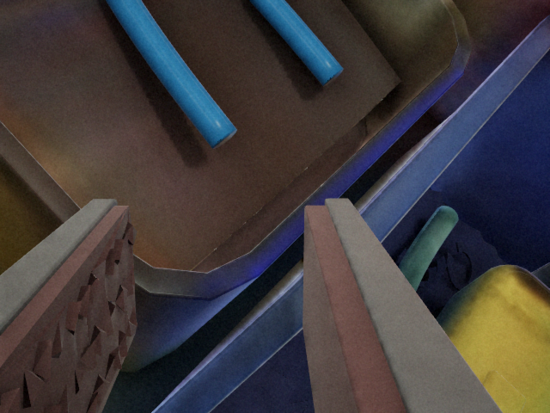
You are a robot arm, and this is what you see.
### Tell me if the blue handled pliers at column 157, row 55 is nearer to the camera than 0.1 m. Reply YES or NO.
NO

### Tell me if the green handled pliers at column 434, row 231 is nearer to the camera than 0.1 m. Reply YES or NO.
NO

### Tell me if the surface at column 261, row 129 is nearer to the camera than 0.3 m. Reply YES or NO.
YES

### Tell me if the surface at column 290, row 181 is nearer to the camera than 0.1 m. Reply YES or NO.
NO

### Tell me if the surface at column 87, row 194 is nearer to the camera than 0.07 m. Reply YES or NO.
NO

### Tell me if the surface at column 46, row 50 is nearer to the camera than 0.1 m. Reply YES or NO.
NO

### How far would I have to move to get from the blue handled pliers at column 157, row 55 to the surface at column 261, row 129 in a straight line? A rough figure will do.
The blue handled pliers at column 157, row 55 and the surface at column 261, row 129 are 0.05 m apart.

